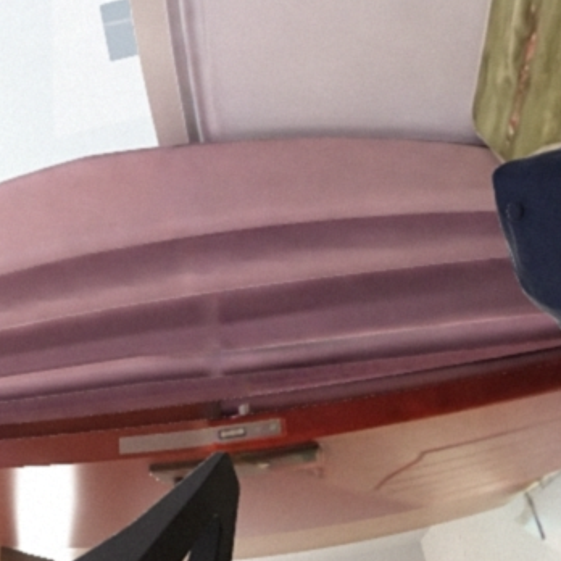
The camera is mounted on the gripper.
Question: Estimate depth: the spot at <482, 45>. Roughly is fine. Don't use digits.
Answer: fifty-nine centimetres

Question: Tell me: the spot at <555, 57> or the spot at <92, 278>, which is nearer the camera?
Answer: the spot at <555, 57>

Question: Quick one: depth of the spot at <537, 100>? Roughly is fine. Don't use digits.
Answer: forty-seven centimetres

